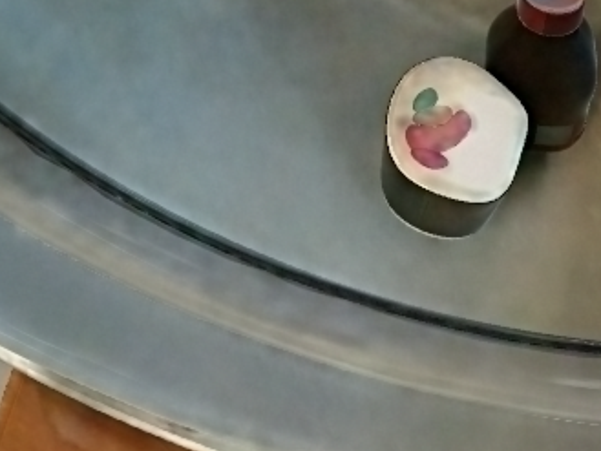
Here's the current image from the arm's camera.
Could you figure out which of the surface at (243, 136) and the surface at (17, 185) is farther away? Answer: the surface at (243, 136)
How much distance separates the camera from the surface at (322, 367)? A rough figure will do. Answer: 15 centimeters
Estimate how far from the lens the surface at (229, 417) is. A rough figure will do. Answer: 15 centimeters
